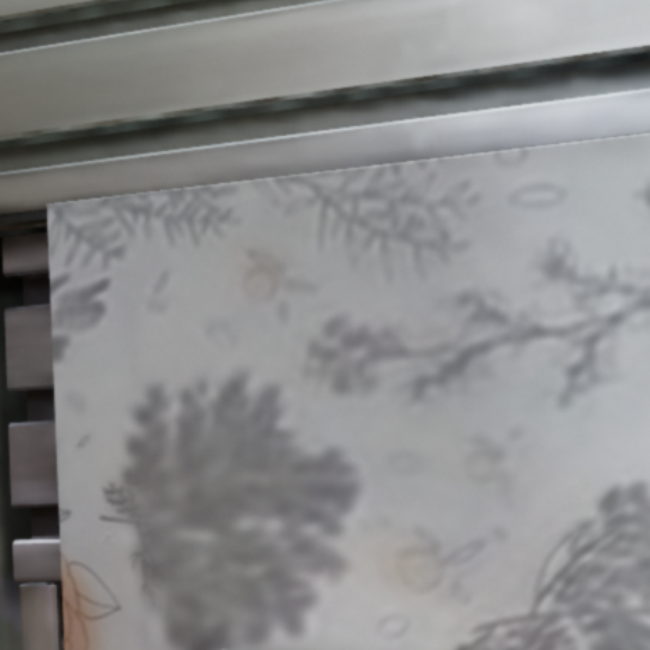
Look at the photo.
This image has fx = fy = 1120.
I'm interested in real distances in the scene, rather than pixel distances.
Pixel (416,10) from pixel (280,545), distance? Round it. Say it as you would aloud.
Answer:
Five inches.
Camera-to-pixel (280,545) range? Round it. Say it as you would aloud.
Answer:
Ten inches.
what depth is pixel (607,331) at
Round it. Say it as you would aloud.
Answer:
Nine inches.
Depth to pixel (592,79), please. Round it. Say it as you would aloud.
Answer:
Ten inches.
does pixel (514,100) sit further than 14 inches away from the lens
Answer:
No.
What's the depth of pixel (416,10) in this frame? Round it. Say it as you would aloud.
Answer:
Ten inches.
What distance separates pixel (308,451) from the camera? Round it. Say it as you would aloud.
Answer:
Ten inches.
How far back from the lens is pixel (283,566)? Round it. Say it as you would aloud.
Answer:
Ten inches.
